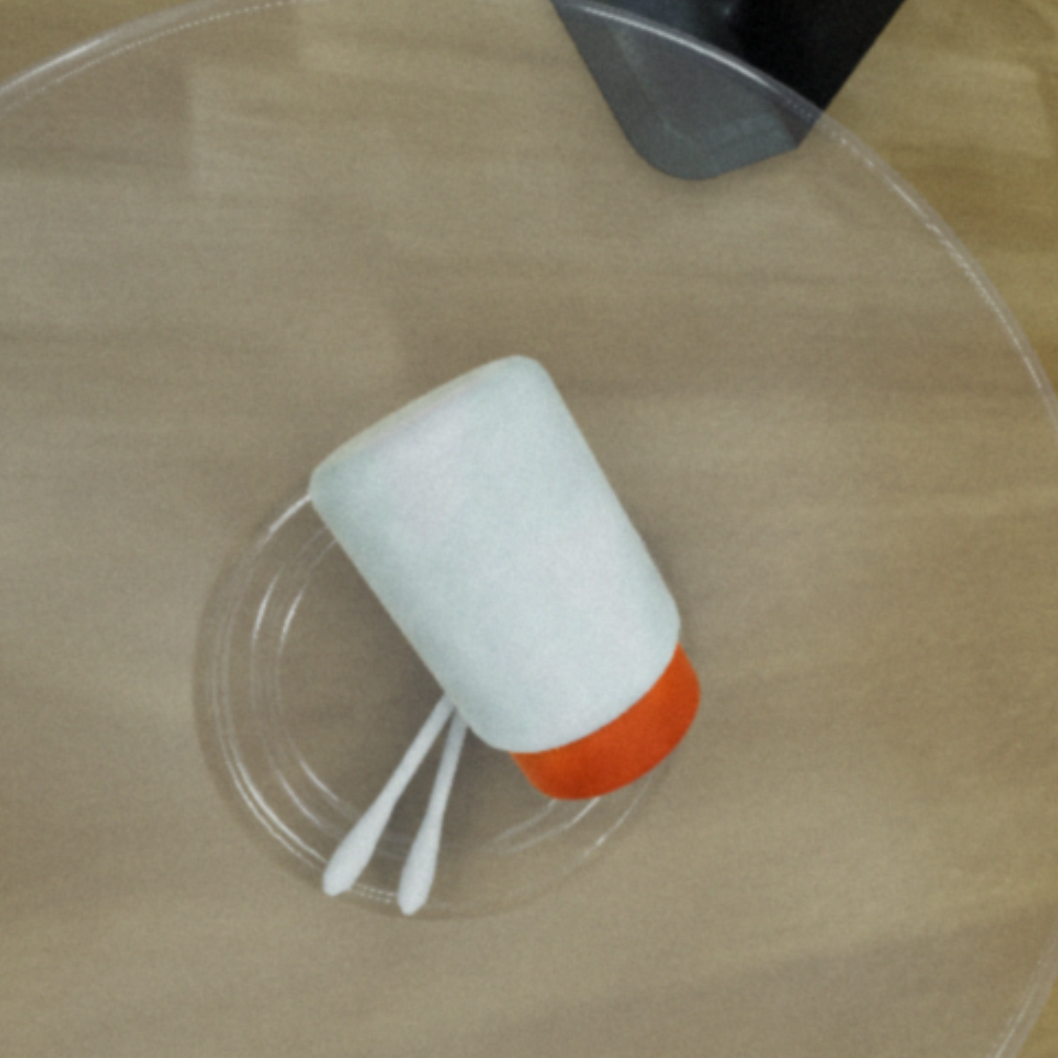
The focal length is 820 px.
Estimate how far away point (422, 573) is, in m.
0.10
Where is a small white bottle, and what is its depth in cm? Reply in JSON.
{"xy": [508, 604], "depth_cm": 9.6}
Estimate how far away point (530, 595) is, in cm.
9.6
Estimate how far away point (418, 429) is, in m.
0.09
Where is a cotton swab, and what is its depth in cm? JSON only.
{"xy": [422, 881], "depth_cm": 12.1}
